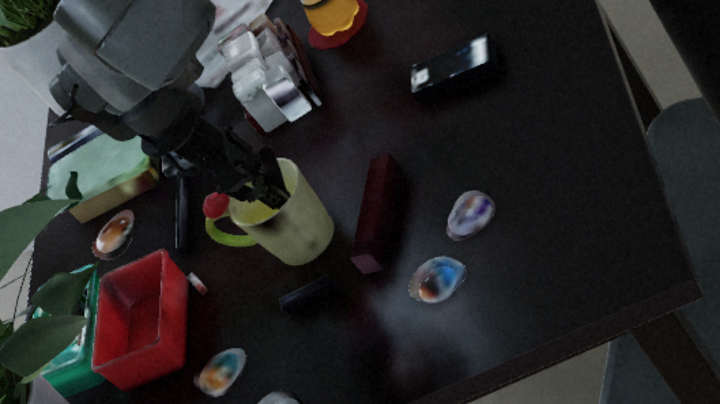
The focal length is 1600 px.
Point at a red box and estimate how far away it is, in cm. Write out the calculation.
Location: (127, 329)
Endpoints: (137, 387), (143, 257)
Span in pixels = sqrt((143 - 137)**2 + (387 - 257)**2) = 130 px
True span ~ 15.8 cm
Depth = focal length * true span / span in pixels = 1600 * 15.8 / 130 = 194.5 cm
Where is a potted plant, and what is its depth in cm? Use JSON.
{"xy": [2, 396], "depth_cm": 168.0}
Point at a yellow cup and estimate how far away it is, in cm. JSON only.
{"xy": [312, 226], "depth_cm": 179.5}
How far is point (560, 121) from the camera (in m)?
1.754
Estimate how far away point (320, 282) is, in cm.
176.3
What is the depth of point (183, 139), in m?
1.679
